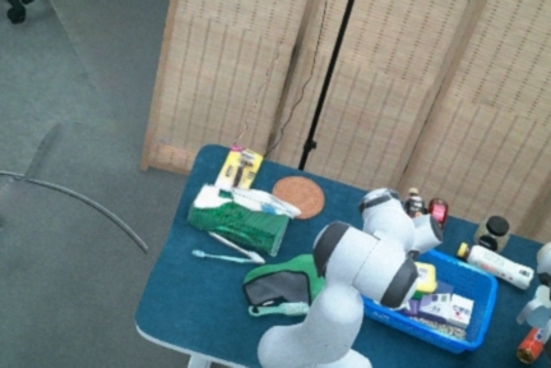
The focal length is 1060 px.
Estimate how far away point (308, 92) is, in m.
3.61
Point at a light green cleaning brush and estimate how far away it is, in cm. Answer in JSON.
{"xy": [302, 311], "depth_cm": 279.2}
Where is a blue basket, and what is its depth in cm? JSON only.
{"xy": [476, 327], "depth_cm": 281.5}
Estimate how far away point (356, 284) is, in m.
2.07
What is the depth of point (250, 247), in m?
2.92
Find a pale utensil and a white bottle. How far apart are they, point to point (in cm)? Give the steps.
Pale utensil: at (232, 258), depth ~ 287.3 cm
White bottle: at (500, 263), depth ~ 299.8 cm
Difference in the image plane ~ 74.9 cm
Depth difference = 299.8 - 287.3 = 12.5 cm
Total distance = sqrt(difference in the image plane**2 + depth difference**2) = sqrt(74.9**2 + 12.5**2) = 75.9 cm
